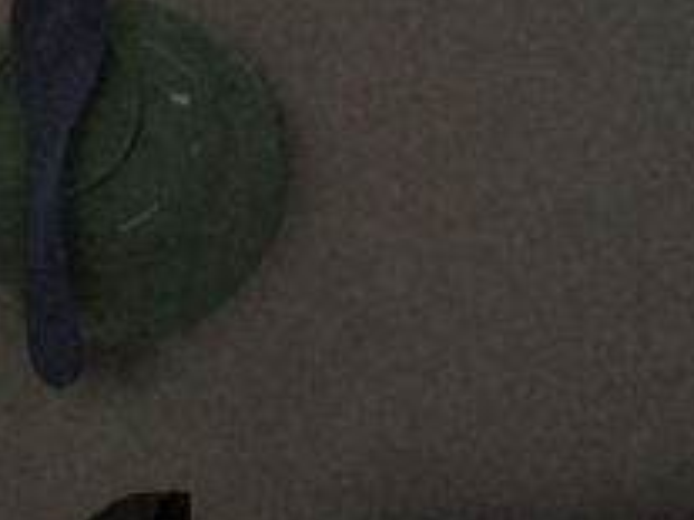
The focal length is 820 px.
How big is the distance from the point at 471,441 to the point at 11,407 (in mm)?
190

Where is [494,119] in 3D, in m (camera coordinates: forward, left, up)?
(0.338, -0.063, 0.059)

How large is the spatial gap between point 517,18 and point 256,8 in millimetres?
117

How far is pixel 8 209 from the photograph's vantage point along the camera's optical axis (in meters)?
0.27

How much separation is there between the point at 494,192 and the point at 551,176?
0.084 feet

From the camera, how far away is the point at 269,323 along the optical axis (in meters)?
0.33

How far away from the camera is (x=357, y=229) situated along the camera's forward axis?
0.33 meters

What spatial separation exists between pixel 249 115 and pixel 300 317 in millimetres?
83

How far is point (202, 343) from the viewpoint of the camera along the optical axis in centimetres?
32.6

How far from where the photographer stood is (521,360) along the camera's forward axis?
1.052ft

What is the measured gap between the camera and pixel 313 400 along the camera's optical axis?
1.052 feet

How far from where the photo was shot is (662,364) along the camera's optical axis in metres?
0.32

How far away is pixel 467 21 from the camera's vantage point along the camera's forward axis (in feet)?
1.14

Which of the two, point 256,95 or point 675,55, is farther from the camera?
point 675,55

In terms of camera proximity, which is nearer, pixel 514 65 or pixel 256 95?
pixel 256 95

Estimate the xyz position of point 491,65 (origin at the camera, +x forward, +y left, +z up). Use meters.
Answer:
(0.343, -0.063, 0.083)
